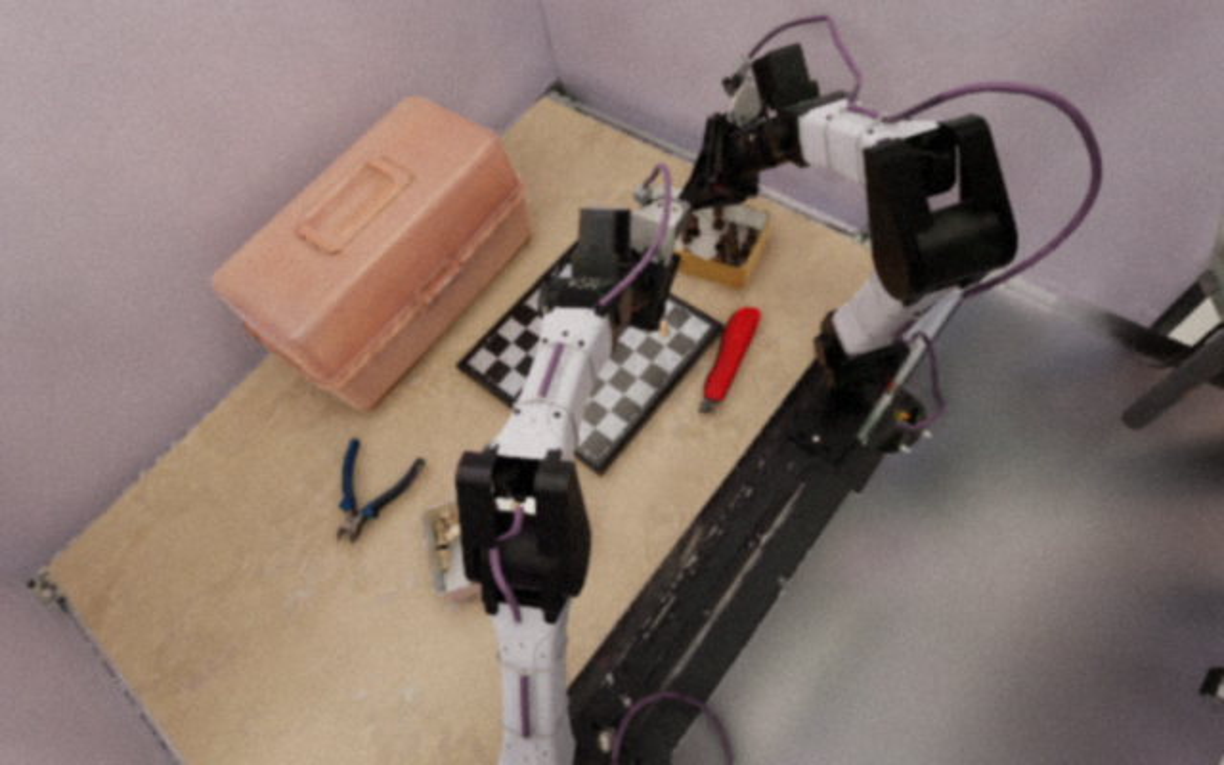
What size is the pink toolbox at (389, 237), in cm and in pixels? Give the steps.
True span ~ 41.9 cm
Edge pixels: (280, 357), (489, 129)
Span in pixels = sqrt((489 - 280)**2 + (357 - 129)**2) = 309 px
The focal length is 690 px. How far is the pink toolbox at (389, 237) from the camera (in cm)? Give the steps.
Depth = focal length * true span / span in pixels = 690 * 41.9 / 309 = 93.6 cm
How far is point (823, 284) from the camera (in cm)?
101.9
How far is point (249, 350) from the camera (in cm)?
109.8
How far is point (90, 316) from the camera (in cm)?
88.0
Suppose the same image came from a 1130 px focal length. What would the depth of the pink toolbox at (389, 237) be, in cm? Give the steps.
Depth = focal length * true span / span in pixels = 1130 * 41.9 / 309 = 153.2 cm
